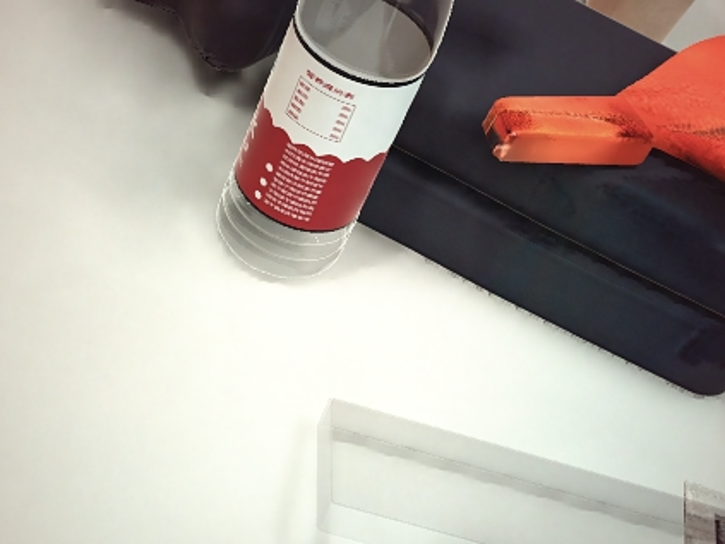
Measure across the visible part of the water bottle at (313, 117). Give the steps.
True span ≈ 6.1 cm
Edges: (260, 96), (388, 148)
Span in the image = √((388 - 260)² + (148 - 96)²) = 138 px
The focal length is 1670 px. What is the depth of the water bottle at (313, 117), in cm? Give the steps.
Depth = focal length × true span / span in the image = 1670 × 6.1 / 138 = 73.8 cm
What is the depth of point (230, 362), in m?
0.74
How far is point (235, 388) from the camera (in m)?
0.73
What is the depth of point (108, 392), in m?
0.70
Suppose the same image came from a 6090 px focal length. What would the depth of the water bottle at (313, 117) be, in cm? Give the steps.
Depth = focal length × true span / span in the image = 6090 × 6.1 / 138 = 269.2 cm
